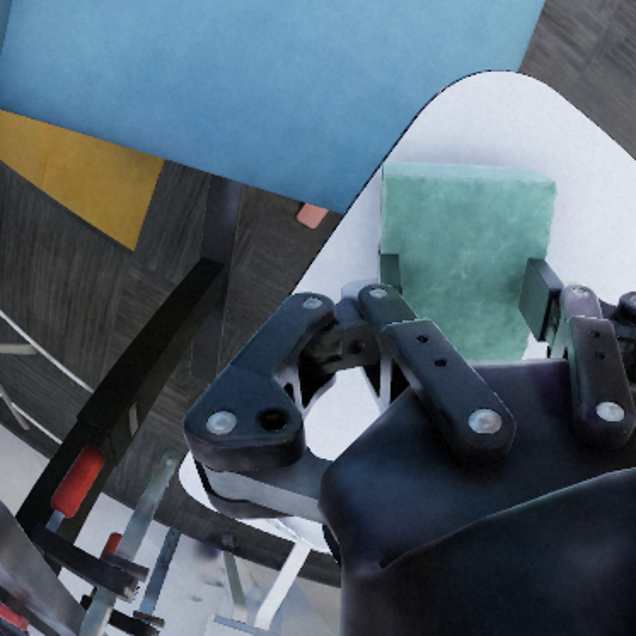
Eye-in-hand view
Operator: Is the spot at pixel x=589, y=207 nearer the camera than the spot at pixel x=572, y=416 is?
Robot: No
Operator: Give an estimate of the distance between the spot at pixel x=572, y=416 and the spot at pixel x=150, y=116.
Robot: 381 millimetres
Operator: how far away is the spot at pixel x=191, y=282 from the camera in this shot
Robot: 741 millimetres
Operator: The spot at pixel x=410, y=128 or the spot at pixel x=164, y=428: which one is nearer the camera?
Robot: The spot at pixel x=410, y=128
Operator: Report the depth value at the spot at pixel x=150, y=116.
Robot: 335 millimetres
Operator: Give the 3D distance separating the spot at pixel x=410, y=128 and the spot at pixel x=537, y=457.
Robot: 127 millimetres
